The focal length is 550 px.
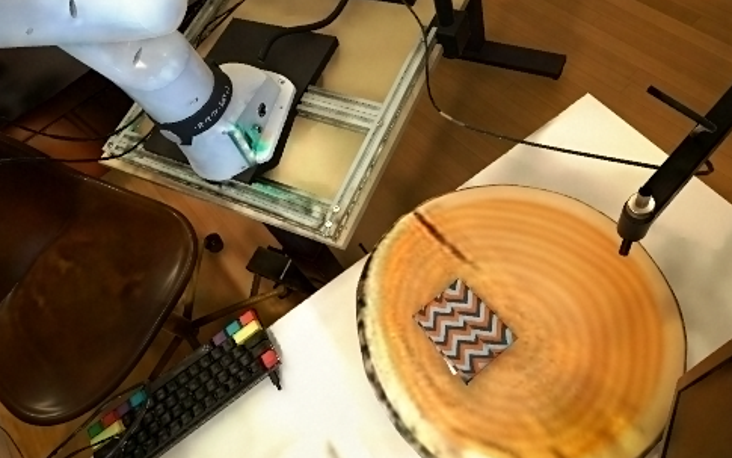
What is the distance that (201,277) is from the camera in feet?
5.880

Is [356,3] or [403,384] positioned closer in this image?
[403,384]

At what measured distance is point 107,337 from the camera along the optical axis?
3.991ft

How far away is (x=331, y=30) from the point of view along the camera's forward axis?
40.77 inches

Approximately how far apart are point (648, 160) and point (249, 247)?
4.253 feet

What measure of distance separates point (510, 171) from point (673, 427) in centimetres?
42.1

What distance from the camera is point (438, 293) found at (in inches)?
27.03

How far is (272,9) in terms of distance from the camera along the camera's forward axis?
1.106 meters

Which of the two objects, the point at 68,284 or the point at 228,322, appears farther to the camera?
the point at 228,322

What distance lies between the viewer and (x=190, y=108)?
78.0cm

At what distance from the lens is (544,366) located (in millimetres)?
629

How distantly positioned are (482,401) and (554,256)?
0.650 feet

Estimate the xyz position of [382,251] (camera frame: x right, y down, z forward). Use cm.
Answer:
(2.3, 3.0, 73.4)

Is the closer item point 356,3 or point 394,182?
point 356,3

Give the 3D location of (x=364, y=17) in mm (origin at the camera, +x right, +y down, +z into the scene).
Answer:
(-2, -402, 1026)

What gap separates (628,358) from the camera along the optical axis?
24.18 inches

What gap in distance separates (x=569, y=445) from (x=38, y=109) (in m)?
1.835
